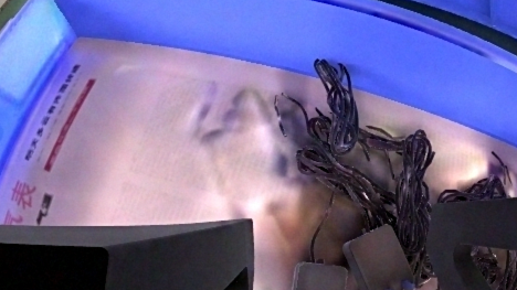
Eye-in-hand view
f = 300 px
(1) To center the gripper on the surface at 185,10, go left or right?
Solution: Left
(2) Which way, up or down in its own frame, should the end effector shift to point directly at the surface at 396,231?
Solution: Down
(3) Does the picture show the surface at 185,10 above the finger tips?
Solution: Yes
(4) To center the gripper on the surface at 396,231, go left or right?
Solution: Right
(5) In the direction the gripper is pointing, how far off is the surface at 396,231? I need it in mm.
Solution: 111 mm
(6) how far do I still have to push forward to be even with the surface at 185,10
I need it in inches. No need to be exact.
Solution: 7 in
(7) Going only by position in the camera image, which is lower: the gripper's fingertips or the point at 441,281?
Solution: The point at 441,281
